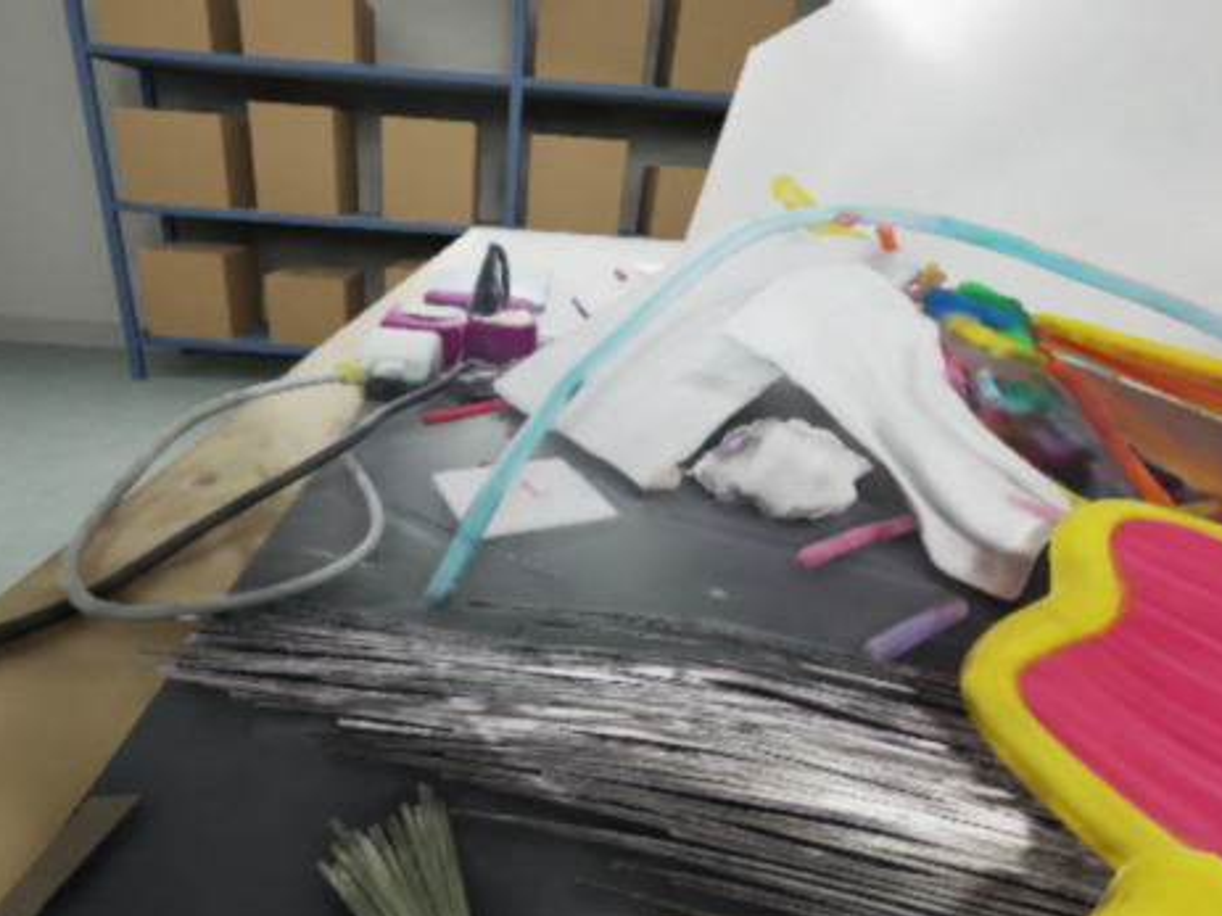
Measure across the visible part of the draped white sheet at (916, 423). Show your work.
Actual size ≈ 14.2 cm
Opposite edges: (779, 277), (1039, 554)
Apparent size = √((1039 - 779)² + (554 - 277)²) = 380 px
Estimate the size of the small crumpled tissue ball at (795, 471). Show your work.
Actual size ≈ 5.9 cm
Opposite edges: (715, 448), (854, 489)
Apparent size = √((854 - 715)² + (489 - 448)²) = 145 px
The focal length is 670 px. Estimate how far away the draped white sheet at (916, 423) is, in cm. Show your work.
Depth = focal length · actual size / apparent size = 670 · 14.2 / 380 = 25.0 cm
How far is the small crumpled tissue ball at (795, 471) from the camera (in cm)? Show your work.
Depth = focal length · actual size / apparent size = 670 · 5.9 / 145 = 27.3 cm
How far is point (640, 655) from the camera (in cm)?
18.1
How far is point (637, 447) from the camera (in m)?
0.277
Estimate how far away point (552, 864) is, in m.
0.125
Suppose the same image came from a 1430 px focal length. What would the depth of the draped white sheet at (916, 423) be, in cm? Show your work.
Depth = focal length · actual size / apparent size = 1430 · 14.2 / 380 = 53.4 cm
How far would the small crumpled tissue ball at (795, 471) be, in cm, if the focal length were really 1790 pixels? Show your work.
Depth = focal length · actual size / apparent size = 1790 · 5.9 / 145 = 72.8 cm
